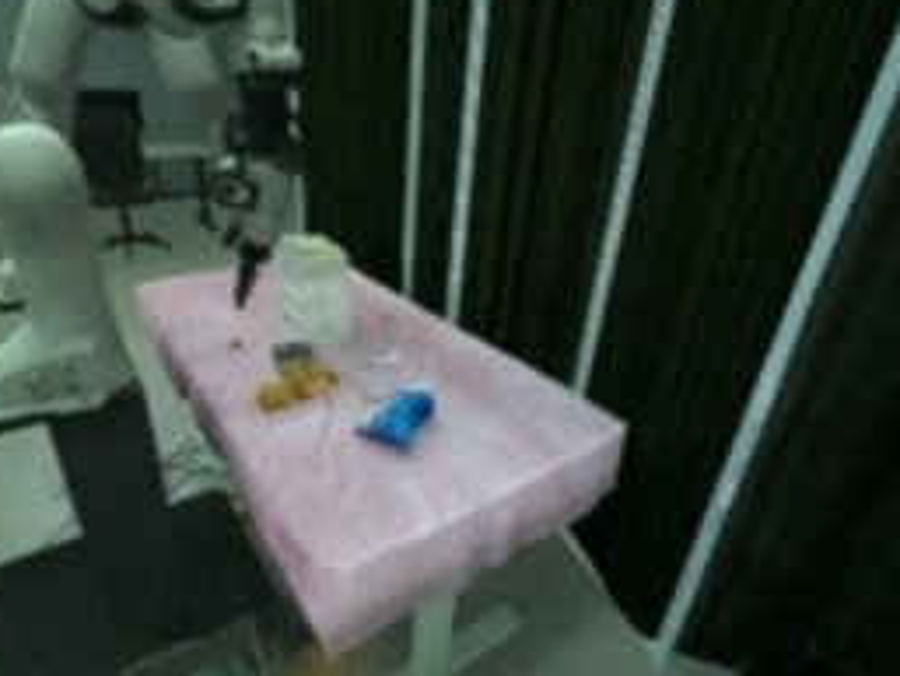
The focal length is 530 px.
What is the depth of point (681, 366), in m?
1.161
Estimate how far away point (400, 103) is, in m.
2.008
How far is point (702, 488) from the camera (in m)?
1.159
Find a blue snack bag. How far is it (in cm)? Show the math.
Location: (390, 425)
Opposite edges: (374, 442), (433, 403)
Apparent size = √((433 − 374)² + (442 − 403)²) = 71 px
Physical size ≈ 14.6 cm
Depth = focal length × physical size / apparent size = 530 × 14.6 / 71 = 109.0 cm
